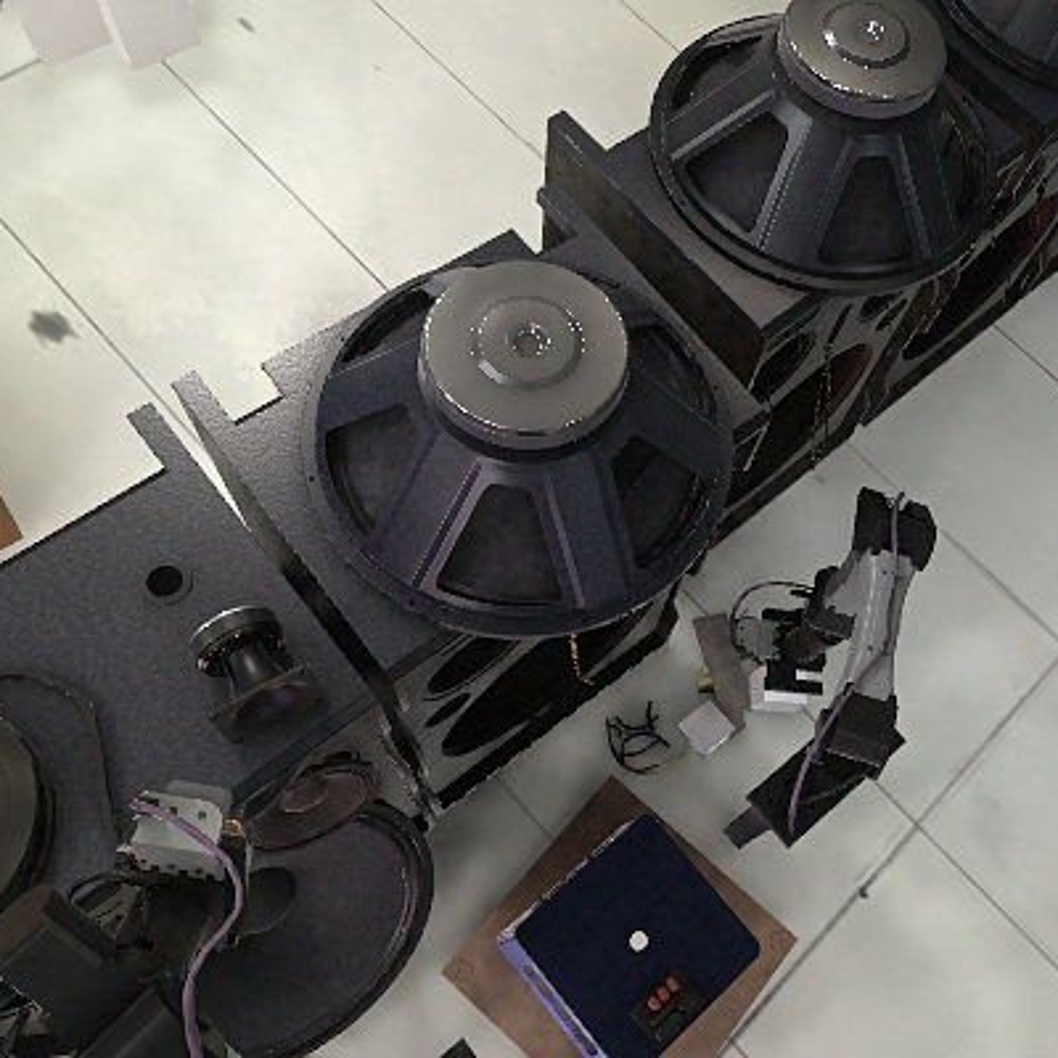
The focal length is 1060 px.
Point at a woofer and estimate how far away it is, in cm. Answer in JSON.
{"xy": [853, 101], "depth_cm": 117.9}
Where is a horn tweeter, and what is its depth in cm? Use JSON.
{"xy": [236, 649], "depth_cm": 95.5}
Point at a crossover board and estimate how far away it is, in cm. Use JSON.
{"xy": [662, 1017], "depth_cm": 139.1}
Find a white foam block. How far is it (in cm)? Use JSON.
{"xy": [710, 718], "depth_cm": 185.7}
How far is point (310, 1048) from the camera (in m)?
1.580
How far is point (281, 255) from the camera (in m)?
2.206
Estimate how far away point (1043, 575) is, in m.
2.149
